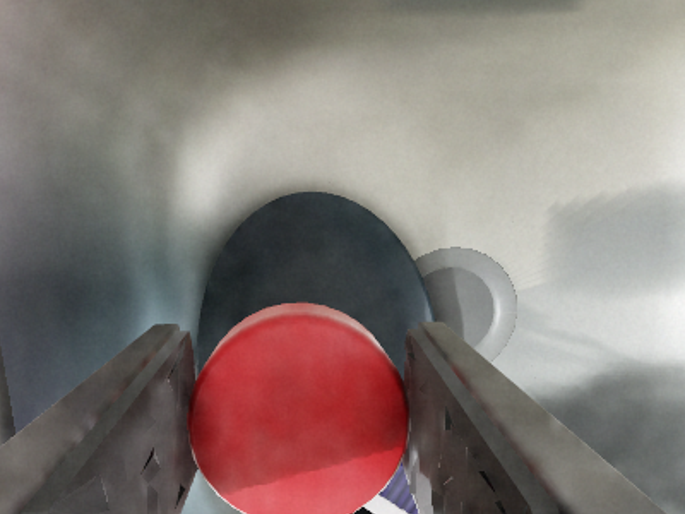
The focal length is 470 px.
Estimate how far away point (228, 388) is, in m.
0.067
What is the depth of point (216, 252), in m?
0.289
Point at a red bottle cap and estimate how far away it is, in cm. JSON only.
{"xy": [271, 394], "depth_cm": 6.8}
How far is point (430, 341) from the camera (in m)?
0.068
